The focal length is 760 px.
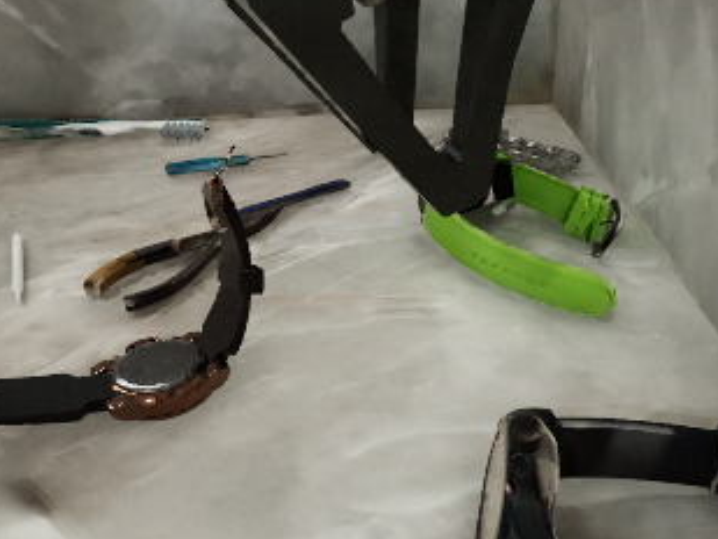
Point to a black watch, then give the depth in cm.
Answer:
(519, 442), 19.0 cm

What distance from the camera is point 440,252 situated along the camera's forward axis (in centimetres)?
39.3

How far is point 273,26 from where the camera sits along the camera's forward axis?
0.451 feet

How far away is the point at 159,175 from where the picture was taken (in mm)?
509

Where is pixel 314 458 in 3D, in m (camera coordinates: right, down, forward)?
(-0.015, 0.067, 0.264)

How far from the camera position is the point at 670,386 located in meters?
0.286

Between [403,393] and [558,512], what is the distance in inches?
3.14

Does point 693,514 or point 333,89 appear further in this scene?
point 693,514

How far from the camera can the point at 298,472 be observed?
0.259 metres

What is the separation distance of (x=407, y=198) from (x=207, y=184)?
7.35 inches

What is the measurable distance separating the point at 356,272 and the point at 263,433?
4.79 inches

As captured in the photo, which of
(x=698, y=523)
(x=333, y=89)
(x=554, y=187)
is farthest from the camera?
(x=554, y=187)

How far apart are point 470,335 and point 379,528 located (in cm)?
11.3

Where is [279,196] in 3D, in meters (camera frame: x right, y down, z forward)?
(-0.047, -0.043, 0.468)

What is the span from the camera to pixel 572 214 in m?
0.395

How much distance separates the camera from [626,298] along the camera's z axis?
0.343 metres

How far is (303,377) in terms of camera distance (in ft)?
1.006

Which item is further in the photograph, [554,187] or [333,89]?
[554,187]
